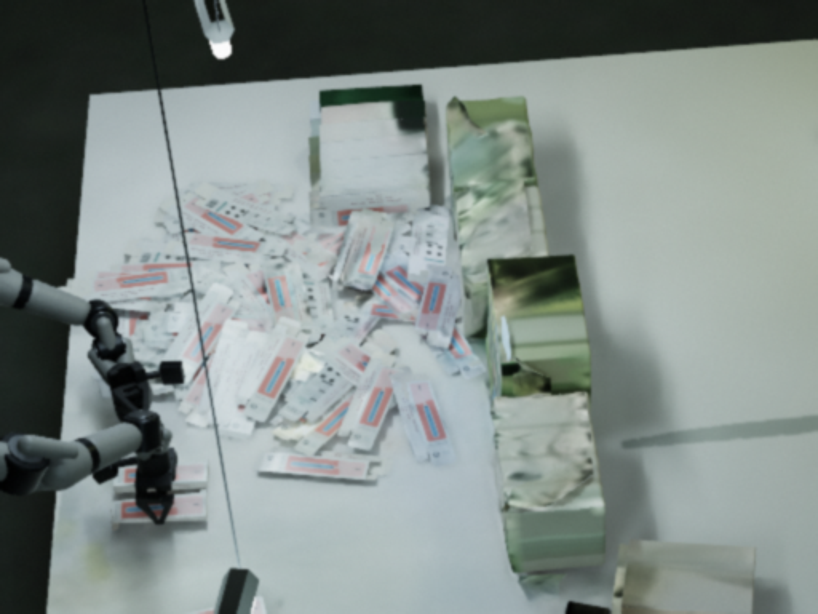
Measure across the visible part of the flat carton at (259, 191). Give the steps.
Real span ≈ 7.4 cm
Edges: (240, 198), (272, 188)
Apparent span = √((272 − 240)² + (198 − 188)²) = 34 px
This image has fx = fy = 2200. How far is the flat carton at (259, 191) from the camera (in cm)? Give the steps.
Depth = focal length × real span ÷ apparent span = 2200 × 7.4 ÷ 34 = 478.8 cm
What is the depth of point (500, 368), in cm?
394.2
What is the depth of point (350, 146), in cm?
464.2
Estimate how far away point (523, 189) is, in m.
4.372
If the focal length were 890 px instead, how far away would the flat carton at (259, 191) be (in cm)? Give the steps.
Depth = focal length × real span ÷ apparent span = 890 × 7.4 ÷ 34 = 193.7 cm
